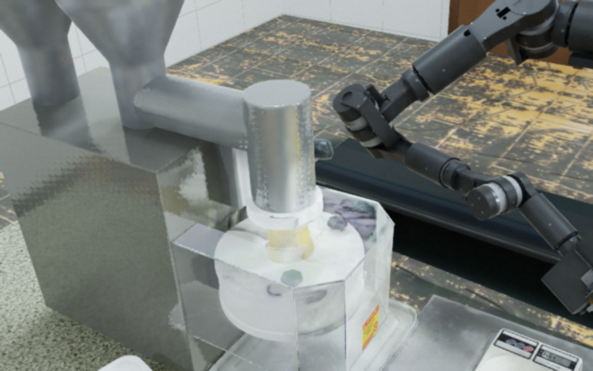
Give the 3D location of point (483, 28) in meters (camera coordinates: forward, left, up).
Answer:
(1.293, -0.365, 0.305)

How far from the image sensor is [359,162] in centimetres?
294.8

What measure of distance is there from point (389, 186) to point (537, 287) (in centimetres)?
70.7

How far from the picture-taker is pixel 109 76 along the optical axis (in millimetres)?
1328

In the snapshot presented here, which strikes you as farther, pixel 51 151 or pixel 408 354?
pixel 408 354

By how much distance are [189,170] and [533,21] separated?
73.1 centimetres

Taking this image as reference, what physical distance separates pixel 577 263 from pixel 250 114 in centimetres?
57.1

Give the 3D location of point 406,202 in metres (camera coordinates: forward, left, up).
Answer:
(2.654, -0.441, -0.066)

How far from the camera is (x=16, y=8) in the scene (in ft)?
3.549

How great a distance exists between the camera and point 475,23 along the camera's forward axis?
1304mm

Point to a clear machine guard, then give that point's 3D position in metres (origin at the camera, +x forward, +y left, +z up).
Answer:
(291,289), at (0.944, 0.007, -0.148)

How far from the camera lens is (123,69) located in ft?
3.480

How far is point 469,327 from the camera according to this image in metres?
1.312

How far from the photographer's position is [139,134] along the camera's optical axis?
3.592 feet

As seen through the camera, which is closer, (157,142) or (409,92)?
(157,142)

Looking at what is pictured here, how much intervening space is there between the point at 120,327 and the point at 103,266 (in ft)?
0.487

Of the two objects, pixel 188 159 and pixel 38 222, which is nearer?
pixel 188 159

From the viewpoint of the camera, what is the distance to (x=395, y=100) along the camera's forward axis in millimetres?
1329
